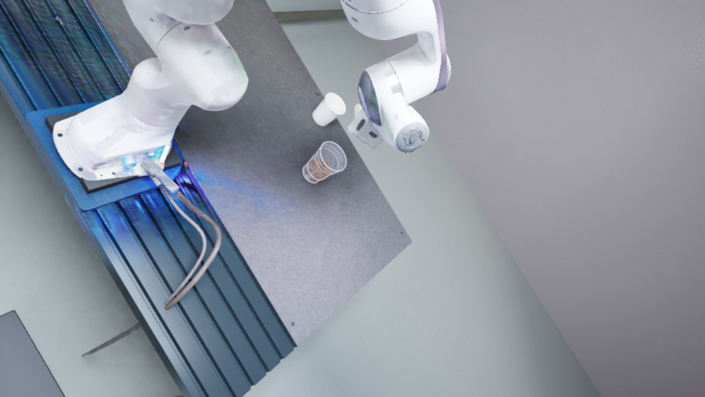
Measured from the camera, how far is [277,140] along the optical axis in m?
1.177

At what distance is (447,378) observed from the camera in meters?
2.341

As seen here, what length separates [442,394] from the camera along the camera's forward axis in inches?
88.98

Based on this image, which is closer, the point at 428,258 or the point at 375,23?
the point at 375,23

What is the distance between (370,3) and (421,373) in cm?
216.0

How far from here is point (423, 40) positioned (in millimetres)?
662

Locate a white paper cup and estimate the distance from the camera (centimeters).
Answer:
(334, 109), 133.7 centimeters

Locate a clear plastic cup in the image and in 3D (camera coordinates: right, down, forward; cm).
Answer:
(318,171), at (-9.9, -7.9, 113.3)

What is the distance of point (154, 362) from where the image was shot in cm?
142.4

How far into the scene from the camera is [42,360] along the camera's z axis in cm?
116.2

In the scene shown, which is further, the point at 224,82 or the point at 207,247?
the point at 207,247

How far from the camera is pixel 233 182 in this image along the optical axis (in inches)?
40.25

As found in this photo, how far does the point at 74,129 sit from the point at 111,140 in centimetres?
7.3

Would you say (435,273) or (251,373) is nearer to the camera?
(251,373)

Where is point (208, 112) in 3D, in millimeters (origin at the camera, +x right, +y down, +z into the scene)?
(-392, -236, 1062)

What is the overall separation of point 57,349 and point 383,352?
1.447 m

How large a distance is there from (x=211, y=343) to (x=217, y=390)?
94 mm

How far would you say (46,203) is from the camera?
1.406 meters

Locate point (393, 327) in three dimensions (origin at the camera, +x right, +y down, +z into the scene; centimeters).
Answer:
(23.5, 73.5, 222.6)
